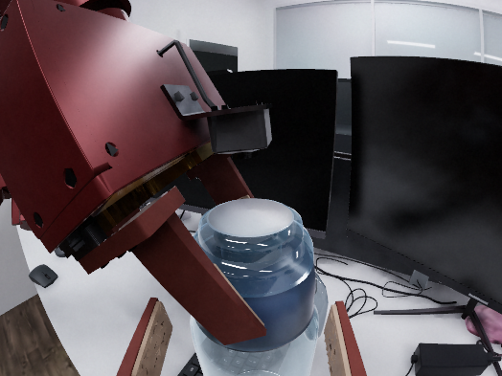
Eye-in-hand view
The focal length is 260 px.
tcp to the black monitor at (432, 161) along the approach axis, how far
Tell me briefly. Estimated 26.5 cm.
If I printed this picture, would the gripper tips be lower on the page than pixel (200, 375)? No.
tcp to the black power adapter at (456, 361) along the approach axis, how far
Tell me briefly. Estimated 5.7 cm.
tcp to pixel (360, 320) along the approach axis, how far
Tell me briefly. Estimated 20.7 cm.
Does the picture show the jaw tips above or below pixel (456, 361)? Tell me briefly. The jaw tips appear above pixel (456, 361) in the picture.
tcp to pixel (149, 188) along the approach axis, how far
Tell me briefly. Estimated 1.3 cm.
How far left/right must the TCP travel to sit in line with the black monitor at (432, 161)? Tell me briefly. Should be 26.5 cm to the right.
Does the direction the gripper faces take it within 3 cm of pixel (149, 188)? No
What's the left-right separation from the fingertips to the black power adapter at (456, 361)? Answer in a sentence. I'd say 31.8 cm to the right.
